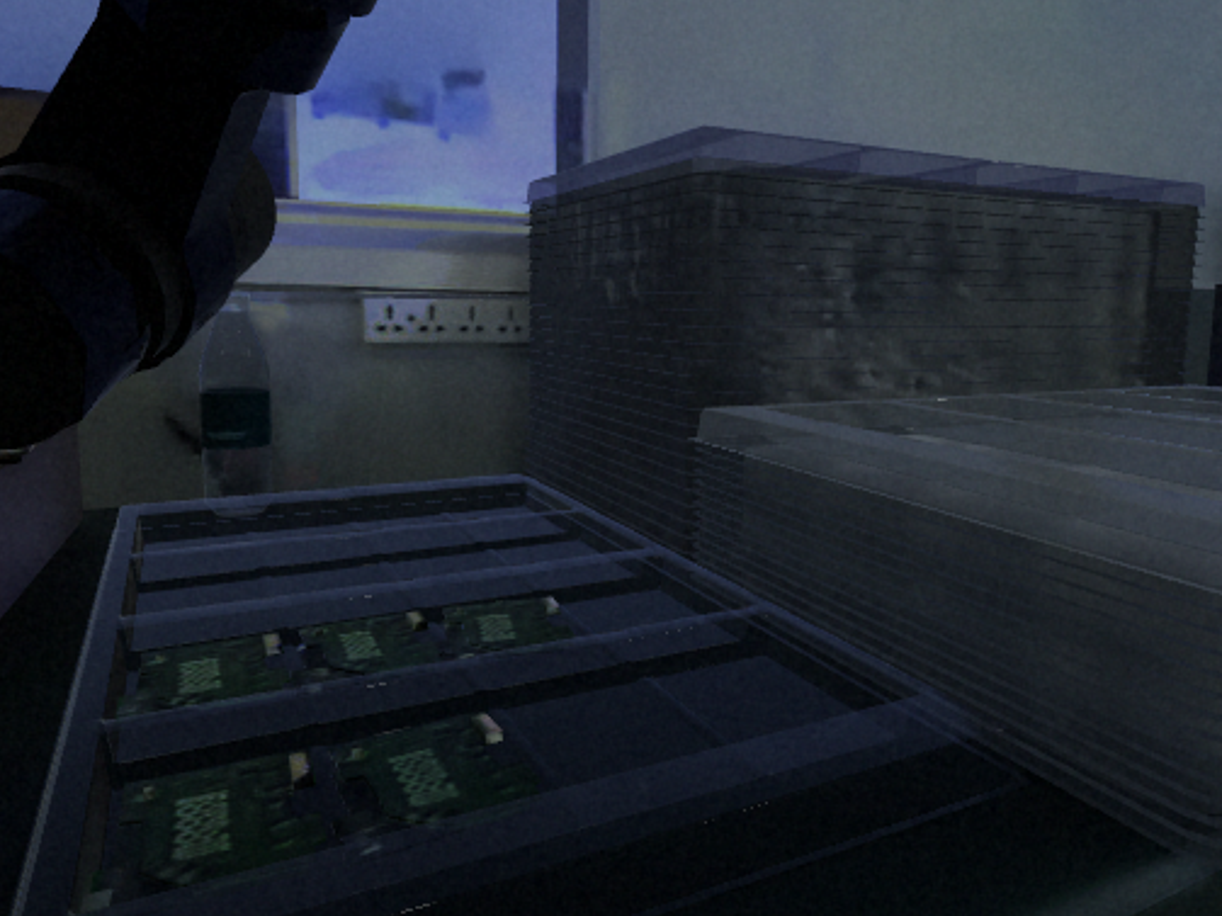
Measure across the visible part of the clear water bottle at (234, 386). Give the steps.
Physical size ≈ 16.8 cm
Endpoints: (232, 311), (238, 495)
Size in pixels = √((238 - 232)² + (495 - 311)²) = 184 px
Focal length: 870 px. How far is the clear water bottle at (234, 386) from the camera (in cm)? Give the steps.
Distance = focal length · physical size / size in pixels = 870 · 16.8 / 184 = 79.4 cm
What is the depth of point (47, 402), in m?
0.215
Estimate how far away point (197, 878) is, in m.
0.293
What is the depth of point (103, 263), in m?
0.222
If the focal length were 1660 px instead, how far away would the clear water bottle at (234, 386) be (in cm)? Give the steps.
Distance = focal length · physical size / size in pixels = 1660 · 16.8 / 184 = 151.6 cm
